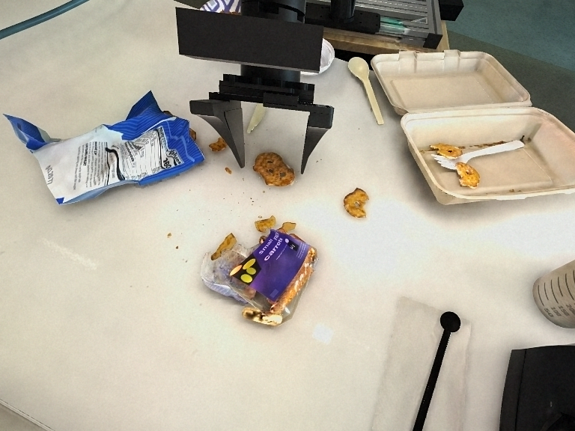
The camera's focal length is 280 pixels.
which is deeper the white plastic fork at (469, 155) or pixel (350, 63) pixel (350, 63)
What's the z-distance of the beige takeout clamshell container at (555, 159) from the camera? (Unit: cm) 35.8
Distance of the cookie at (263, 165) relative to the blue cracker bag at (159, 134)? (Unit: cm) 12.7
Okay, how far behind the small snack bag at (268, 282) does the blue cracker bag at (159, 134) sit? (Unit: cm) 8.7
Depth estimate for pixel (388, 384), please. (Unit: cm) 26.2
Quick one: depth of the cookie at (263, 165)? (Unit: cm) 37.4
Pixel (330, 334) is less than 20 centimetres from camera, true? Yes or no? No
